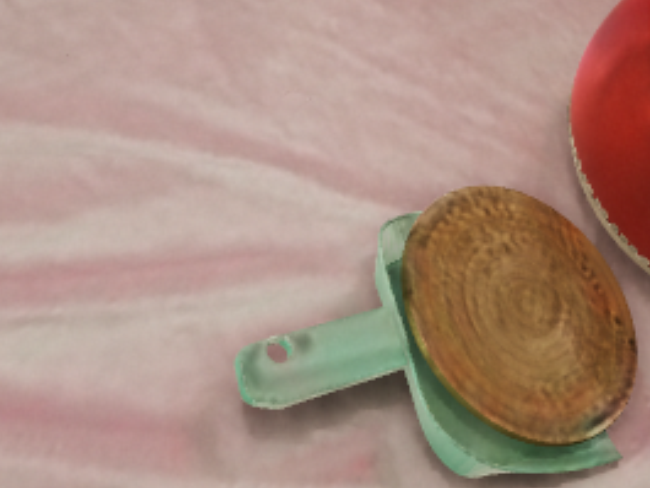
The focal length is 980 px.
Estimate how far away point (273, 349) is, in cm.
47.5
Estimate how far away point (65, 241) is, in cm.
45.6
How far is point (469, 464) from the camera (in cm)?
47.0
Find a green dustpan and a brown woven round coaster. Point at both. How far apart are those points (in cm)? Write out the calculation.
Green dustpan: pixel (302, 376), depth ≈ 44.4 cm
Brown woven round coaster: pixel (521, 315), depth ≈ 53.6 cm
Offset across the image ≈ 10.7 cm
Depth offset = 53.6 - 44.4 = 9.2 cm
Total distance = √(offset across the image² + depth offset²) = √(10.7² + 9.2²) = 14.1 cm
